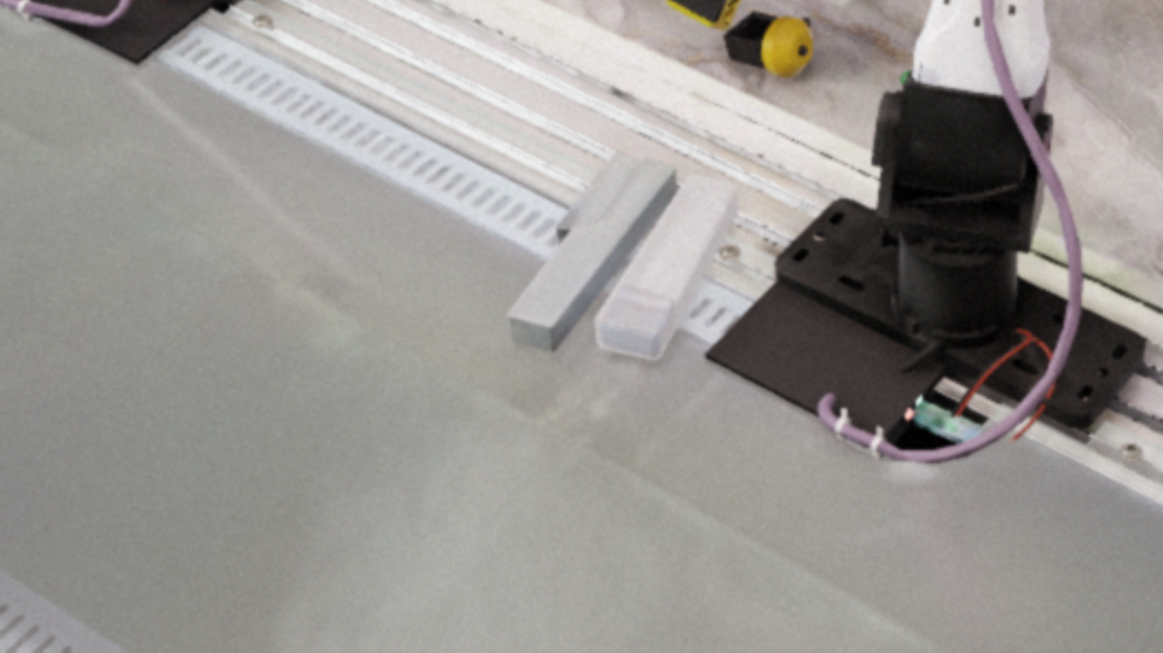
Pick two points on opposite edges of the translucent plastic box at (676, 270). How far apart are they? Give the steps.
Actual size ≈ 3.7 cm
Opposite edges: (640, 250), (699, 283)
Size in pixels = √((699 − 640)² + (283 − 250)²) = 68 px
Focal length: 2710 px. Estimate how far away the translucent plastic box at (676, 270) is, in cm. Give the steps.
Depth = focal length × actual size / size in pixels = 2710 × 3.7 / 68 = 147.5 cm
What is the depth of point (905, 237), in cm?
141.1
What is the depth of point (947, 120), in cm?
137.0
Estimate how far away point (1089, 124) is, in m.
1.586
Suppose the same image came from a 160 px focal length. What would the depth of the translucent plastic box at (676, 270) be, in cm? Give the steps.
Depth = focal length × actual size / size in pixels = 160 × 3.7 / 68 = 8.7 cm
